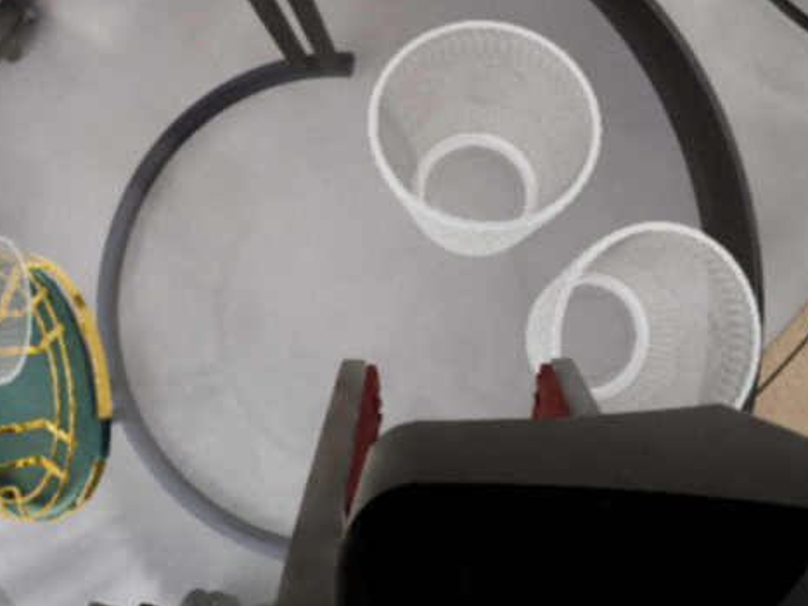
lateral correction for the gold cup rack at x=102, y=388 ... 8.0 inches to the left
Image vertical correction to aim the gripper at the gold cup rack at x=102, y=388 ... down
horizontal and vertical end effector correction for the clear glass tumbler at x=497, y=92 ... 1.0 inches to the right / 2.4 inches up
